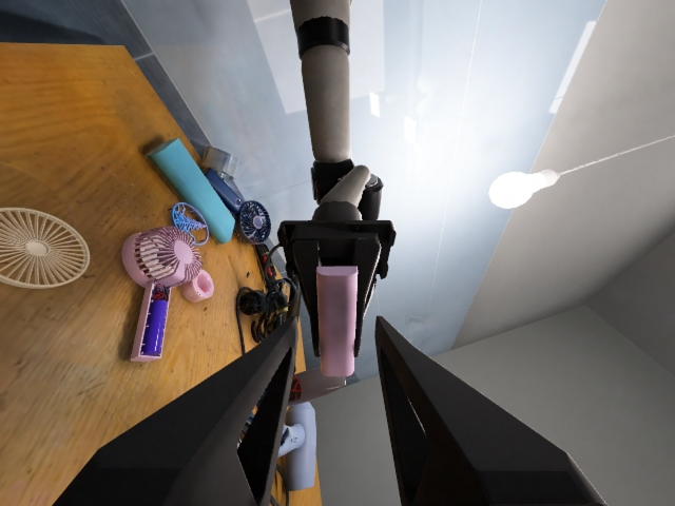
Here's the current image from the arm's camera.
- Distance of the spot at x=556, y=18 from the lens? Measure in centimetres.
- 45.9 cm.
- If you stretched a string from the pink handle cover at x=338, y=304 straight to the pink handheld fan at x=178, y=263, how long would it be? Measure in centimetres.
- 21.5 cm.
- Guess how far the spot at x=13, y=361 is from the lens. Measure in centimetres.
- 13.0 cm.
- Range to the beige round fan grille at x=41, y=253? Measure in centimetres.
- 15.7 cm.
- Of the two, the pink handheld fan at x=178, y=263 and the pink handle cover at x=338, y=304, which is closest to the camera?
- The pink handle cover.
